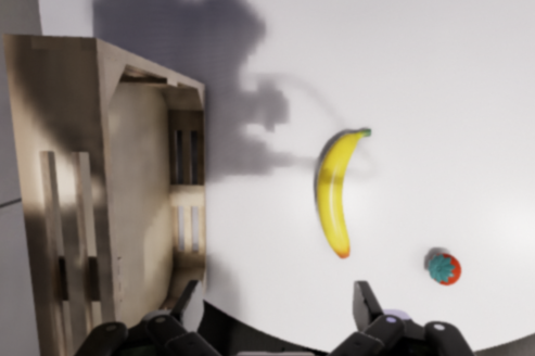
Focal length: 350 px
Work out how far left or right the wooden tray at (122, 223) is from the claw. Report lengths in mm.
left: 157
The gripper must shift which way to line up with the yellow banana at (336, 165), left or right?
right
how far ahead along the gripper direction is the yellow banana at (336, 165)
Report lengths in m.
0.261
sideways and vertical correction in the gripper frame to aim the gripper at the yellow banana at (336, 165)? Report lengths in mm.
right: 71 and up: 38
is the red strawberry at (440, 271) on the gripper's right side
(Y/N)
Y.
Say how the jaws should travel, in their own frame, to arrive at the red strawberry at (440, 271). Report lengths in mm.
right: 220, down: 113 and forward: 264
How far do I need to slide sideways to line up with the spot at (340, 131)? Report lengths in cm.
right: 8.0
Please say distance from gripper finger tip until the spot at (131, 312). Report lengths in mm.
241
